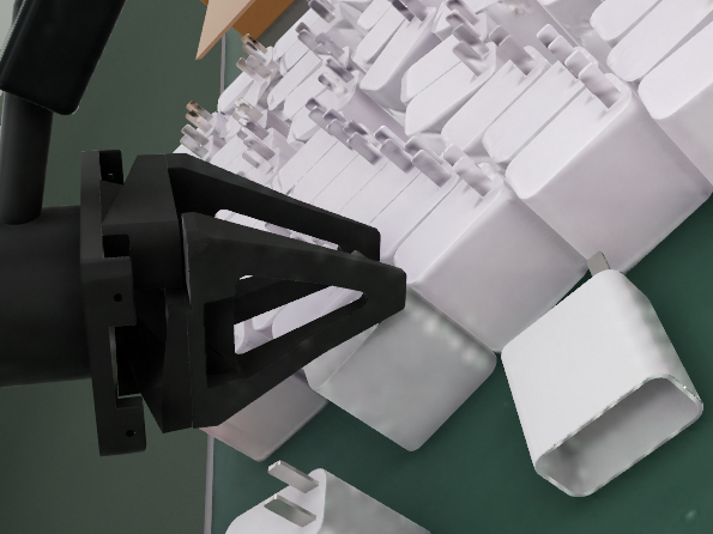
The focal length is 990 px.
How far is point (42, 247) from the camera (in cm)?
29.6
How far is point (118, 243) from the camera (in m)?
0.29
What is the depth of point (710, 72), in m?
0.30
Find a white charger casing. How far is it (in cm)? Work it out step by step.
Position in the image: (566, 384)
Edges: (544, 316), (643, 458)
Apparent size = √((643 − 544)² + (458 − 316)²) = 173 px
Actual size ≈ 5.6 cm
Distance from the camera = focal length × actual size ÷ apparent size = 990 × 5.6 ÷ 173 = 32.0 cm
